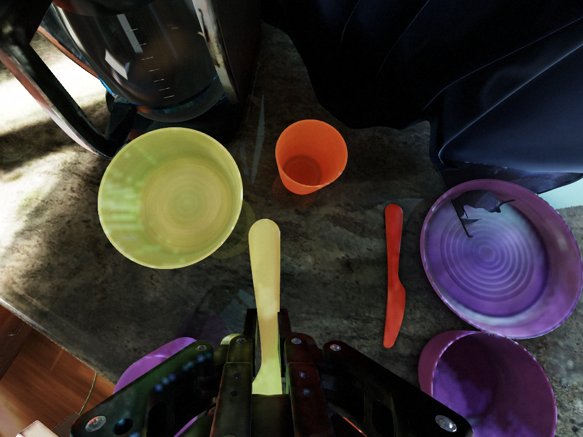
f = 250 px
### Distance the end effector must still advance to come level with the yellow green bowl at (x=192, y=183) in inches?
3.4 in

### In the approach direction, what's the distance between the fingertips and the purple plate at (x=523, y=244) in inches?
5.9 in

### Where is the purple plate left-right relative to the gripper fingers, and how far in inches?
right: 13.0 in

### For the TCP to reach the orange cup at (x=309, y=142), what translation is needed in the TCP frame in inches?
right: 2.2 in; up: 6.0 in; forward: 5.6 in

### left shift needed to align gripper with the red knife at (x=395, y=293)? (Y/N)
N

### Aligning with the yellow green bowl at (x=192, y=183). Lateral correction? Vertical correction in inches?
left: 3.0 in; up: 3.9 in

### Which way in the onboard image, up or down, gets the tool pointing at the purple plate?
up

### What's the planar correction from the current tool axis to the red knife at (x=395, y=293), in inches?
right: 6.3 in; down: 1.4 in

